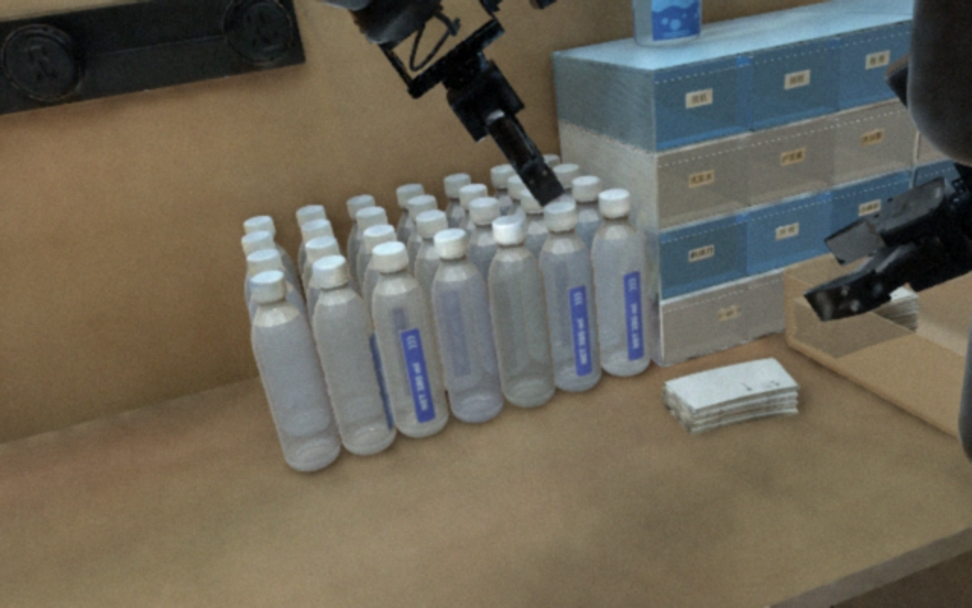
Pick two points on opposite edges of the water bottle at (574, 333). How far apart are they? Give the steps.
True size: about 17.8 cm
Endpoints: (561, 229), (582, 390)
Apparent size = sqrt((582 - 561)^2 + (390 - 229)^2) = 162 px
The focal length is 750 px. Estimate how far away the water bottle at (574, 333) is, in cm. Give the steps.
Depth = focal length * true size / apparent size = 750 * 17.8 / 162 = 82.4 cm
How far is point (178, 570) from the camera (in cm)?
64.0
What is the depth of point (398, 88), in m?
0.873
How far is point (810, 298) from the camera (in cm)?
57.4
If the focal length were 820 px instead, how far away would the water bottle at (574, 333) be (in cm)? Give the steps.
Depth = focal length * true size / apparent size = 820 * 17.8 / 162 = 90.1 cm
